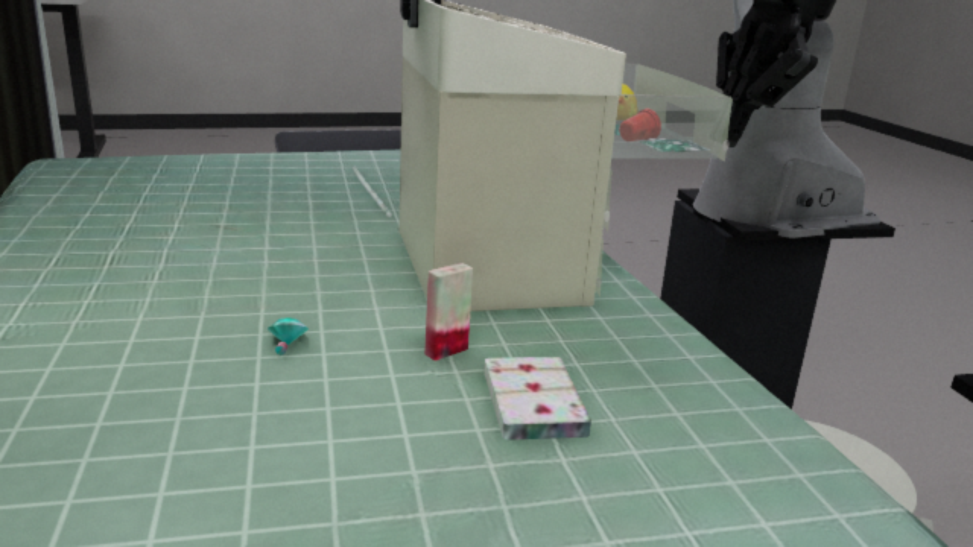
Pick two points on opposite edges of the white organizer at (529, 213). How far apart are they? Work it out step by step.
Actual span ≈ 23.5 cm
Opposite edges: (507, 309), (577, 36)
Span in the image = sqrt((577 - 507)^2 + (309 - 36)^2) = 282 px
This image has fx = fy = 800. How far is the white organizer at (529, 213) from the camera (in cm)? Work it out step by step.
Depth = focal length * actual span / span in the image = 800 * 23.5 / 282 = 66.7 cm
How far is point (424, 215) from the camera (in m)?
0.706
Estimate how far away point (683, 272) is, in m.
1.037
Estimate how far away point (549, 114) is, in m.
0.643
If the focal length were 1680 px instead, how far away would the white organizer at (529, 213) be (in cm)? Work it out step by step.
Depth = focal length * actual span / span in the image = 1680 * 23.5 / 282 = 140.0 cm
